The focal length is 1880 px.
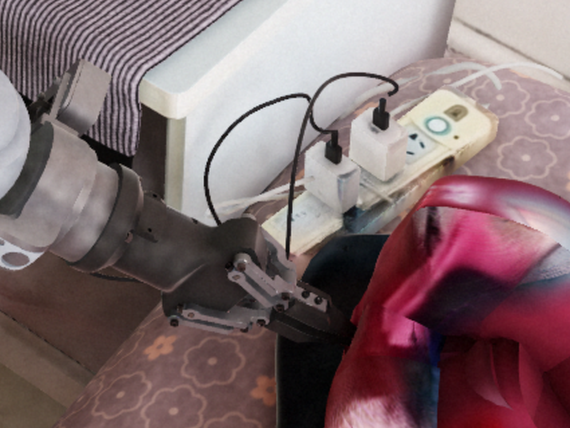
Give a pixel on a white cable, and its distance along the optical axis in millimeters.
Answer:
(264, 195), 1360 millimeters

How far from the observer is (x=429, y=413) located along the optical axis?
3.677 feet

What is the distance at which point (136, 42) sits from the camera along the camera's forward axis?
125.2 centimetres

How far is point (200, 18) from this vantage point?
1.273 meters

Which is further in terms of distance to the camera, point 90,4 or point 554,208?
point 90,4

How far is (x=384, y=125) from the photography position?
1.398 m

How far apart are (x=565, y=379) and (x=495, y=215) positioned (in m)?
0.113

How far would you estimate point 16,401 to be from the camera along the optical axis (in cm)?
189.4

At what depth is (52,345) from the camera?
1.653 metres

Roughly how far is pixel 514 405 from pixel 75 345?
0.637 m

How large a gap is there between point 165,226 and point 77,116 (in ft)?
0.284

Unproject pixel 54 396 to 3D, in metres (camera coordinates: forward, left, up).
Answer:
(1.672, 0.205, -0.162)

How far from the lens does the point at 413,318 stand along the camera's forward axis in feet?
3.870

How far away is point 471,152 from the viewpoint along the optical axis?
4.807 feet

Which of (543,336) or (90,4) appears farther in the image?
(90,4)

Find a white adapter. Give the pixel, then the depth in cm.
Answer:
[373, 141], 140.1 cm

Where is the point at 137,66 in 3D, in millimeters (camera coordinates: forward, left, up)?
(1238, 97, 97)

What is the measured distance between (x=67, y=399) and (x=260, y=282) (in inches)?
21.70

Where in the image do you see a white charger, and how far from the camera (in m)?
(337, 185), 1.381 m

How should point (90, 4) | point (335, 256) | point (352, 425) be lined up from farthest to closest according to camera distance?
point (335, 256)
point (90, 4)
point (352, 425)
